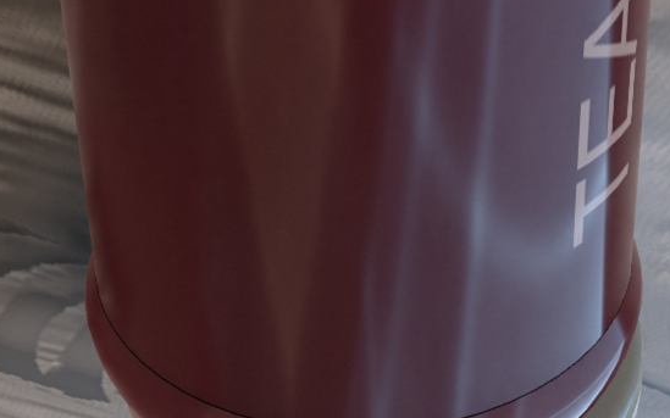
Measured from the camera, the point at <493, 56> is ten centimetres away.
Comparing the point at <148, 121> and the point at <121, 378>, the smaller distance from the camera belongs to the point at <148, 121>.
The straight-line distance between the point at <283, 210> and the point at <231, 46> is two centimetres.
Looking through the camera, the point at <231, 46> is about ten centimetres away.
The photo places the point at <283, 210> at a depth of eleven centimetres.
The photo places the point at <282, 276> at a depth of eleven centimetres.
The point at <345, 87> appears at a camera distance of ten centimetres.
